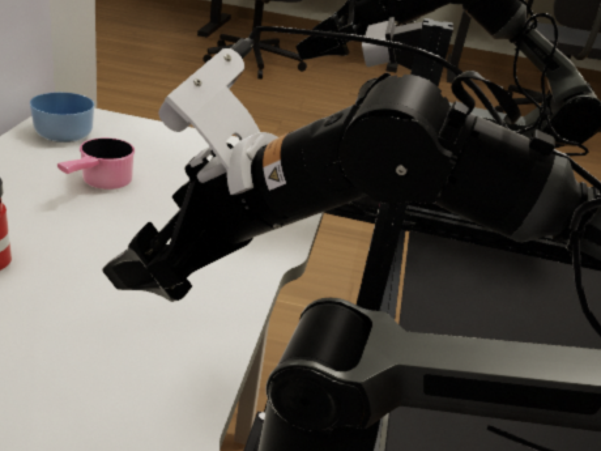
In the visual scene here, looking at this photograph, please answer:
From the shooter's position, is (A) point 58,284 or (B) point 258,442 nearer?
(B) point 258,442

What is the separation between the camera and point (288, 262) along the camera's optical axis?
3.185ft

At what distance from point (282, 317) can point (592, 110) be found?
51.27 inches

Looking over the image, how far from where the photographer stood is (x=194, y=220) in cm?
47.0

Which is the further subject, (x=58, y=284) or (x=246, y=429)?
(x=246, y=429)

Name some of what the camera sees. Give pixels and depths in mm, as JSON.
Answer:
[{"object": "pink saucepan", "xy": [116, 171], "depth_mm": 1067}, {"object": "blue bowl", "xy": [56, 109], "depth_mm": 1265}]

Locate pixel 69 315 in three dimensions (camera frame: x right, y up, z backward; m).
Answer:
(-0.279, -0.109, -0.797)

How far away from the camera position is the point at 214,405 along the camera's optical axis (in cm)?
70.4

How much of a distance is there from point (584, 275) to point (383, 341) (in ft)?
2.101

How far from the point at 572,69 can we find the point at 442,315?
385 millimetres

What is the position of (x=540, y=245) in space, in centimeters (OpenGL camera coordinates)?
(36.4, -3.1, -104.4)

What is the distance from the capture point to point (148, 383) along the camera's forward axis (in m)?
0.718

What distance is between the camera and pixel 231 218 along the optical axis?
1.521 ft

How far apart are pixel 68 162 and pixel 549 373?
0.775m

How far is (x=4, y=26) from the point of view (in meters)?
1.168

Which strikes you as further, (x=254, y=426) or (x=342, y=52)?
(x=342, y=52)

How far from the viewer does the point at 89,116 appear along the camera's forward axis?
1.209m

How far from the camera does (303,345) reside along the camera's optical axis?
0.486 m
